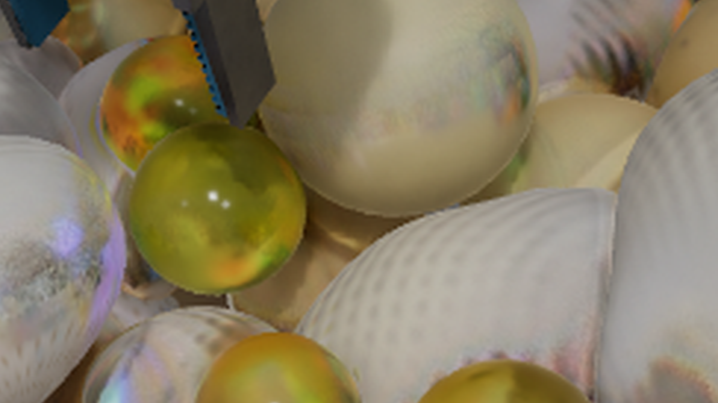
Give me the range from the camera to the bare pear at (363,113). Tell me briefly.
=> From the viewpoint of this photo, the bare pear at (363,113) is 0.493 metres away.
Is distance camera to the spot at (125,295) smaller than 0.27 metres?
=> No
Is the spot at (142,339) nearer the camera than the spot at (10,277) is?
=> No
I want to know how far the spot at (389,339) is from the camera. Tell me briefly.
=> Seen from the camera, the spot at (389,339) lies at a depth of 0.473 metres.
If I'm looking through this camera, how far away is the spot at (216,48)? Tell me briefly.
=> Seen from the camera, the spot at (216,48) lies at a depth of 0.426 metres.
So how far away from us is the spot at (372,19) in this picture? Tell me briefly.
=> The spot at (372,19) sits 0.492 metres from the camera.
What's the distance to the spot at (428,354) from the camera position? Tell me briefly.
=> The spot at (428,354) has a depth from the camera of 0.467 metres.
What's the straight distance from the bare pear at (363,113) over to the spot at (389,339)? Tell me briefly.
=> The bare pear at (363,113) and the spot at (389,339) are 0.065 metres apart.
